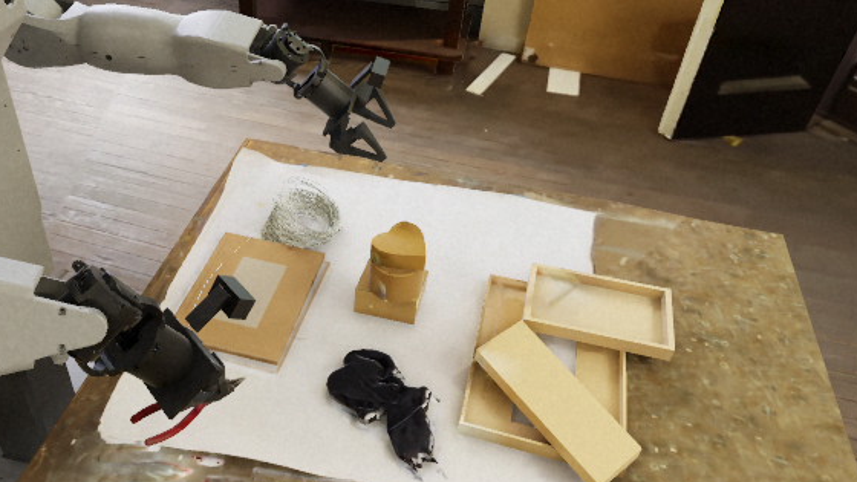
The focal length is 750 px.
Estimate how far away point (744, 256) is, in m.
1.221
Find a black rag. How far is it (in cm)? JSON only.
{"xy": [410, 441], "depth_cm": 91.0}
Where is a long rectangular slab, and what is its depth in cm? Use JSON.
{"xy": [556, 400], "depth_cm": 93.7}
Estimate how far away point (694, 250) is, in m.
1.230
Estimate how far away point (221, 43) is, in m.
1.107
